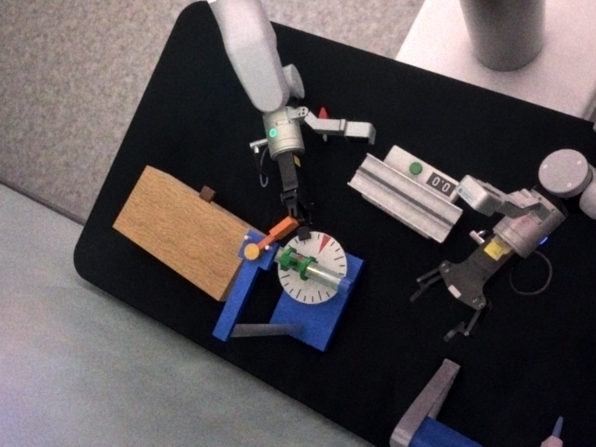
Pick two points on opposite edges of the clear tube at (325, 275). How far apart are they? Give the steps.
Actual size ≈ 7.0 cm
Opposite edges: (307, 267), (351, 288)
Size in the image = √((351 − 307)² + (288 − 267)²) = 49 px
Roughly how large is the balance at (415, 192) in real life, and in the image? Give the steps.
Actual size ≈ 18.0 cm
Opposite edges: (364, 160), (457, 219)
Size in the image = √((457 − 364)² + (219 − 160)²) = 110 px
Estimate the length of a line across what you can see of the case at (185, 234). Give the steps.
Actual size ≈ 15.1 cm
Opposite edges: (165, 263), (215, 192)
Size in the image = √((215 − 165)² + (263 − 192)²) = 87 px
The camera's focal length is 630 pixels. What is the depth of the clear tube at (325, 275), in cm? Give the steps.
Distance = focal length × actual size ÷ size in the image = 630 × 7.0 ÷ 49 = 90.0 cm
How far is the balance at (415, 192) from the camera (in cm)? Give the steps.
Distance = focal length × actual size ÷ size in the image = 630 × 18.0 ÷ 110 = 103.1 cm
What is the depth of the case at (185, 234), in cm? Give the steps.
Distance = focal length × actual size ÷ size in the image = 630 × 15.1 ÷ 87 = 109.3 cm
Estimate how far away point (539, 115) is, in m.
0.983
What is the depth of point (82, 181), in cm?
218.9
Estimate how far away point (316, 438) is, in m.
0.935
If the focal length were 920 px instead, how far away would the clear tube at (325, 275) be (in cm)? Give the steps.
Distance = focal length × actual size ÷ size in the image = 920 × 7.0 ÷ 49 = 131.4 cm
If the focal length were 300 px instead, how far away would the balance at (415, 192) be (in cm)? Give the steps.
Distance = focal length × actual size ÷ size in the image = 300 × 18.0 ÷ 110 = 49.1 cm
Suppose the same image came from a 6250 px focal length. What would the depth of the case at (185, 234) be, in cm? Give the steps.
Distance = focal length × actual size ÷ size in the image = 6250 × 15.1 ÷ 87 = 1084.8 cm
